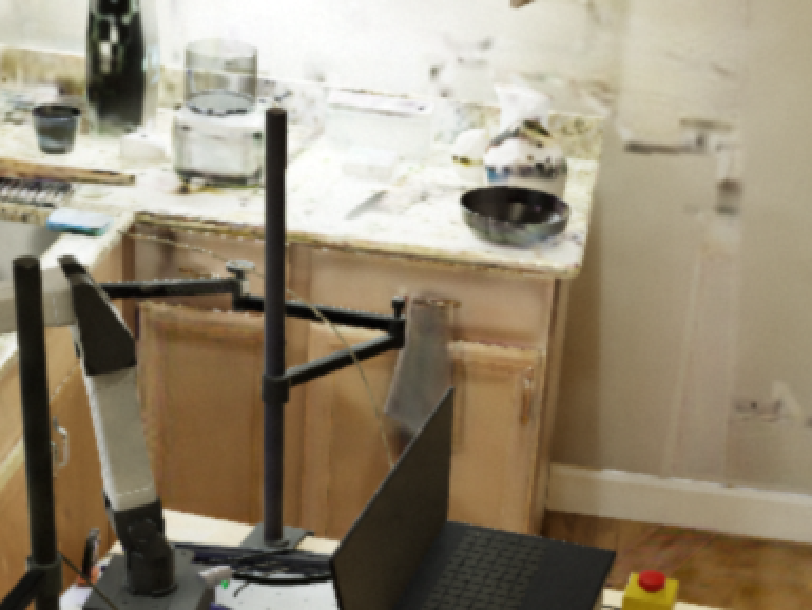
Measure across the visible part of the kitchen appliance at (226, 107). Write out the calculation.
Physical span: about 31.9 cm
Edges: (213, 187), (238, 40)
Span in the image = sqrt((238 - 213)^2 + (187 - 40)^2) = 149 px
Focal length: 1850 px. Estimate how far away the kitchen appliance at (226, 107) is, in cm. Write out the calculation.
Depth = focal length * physical span / span in the image = 1850 * 31.9 / 149 = 396.1 cm
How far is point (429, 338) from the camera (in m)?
3.730
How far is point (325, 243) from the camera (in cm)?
363.9
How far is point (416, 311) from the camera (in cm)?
371.0
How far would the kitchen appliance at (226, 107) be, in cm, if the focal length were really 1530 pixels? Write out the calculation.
Depth = focal length * physical span / span in the image = 1530 * 31.9 / 149 = 327.6 cm
